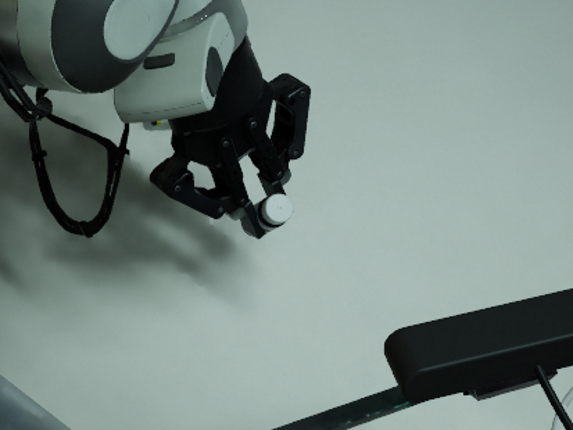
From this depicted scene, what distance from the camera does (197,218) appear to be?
1436mm

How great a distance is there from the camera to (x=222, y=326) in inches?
55.46

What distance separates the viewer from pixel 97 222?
128.1 centimetres

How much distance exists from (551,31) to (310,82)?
21.5 centimetres

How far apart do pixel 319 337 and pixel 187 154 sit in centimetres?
22.8

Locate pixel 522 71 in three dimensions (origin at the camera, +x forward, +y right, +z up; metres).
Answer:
(1.507, 0.199, 0.121)

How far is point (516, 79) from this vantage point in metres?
1.504

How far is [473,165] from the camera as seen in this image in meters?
1.475

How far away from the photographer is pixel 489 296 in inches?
56.64

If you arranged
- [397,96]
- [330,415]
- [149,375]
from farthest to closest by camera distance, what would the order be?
1. [397,96]
2. [149,375]
3. [330,415]

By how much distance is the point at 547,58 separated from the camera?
4.965 ft

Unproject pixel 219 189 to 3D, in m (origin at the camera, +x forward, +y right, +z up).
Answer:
(1.310, -0.049, 0.019)

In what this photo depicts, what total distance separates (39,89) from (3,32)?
0.175 metres

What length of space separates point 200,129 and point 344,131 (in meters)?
0.259

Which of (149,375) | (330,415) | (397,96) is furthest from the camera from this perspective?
(397,96)

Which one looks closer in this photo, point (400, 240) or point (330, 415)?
point (330, 415)

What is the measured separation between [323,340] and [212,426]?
0.113 meters

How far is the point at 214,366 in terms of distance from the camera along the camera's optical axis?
1.397 metres

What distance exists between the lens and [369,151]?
1.470 metres

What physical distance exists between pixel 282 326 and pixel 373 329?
7.3 centimetres

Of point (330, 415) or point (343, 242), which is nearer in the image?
point (330, 415)

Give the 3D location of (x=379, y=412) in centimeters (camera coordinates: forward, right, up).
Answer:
(114.6, 6.0, -12.7)

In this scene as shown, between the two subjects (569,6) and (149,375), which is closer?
(149,375)
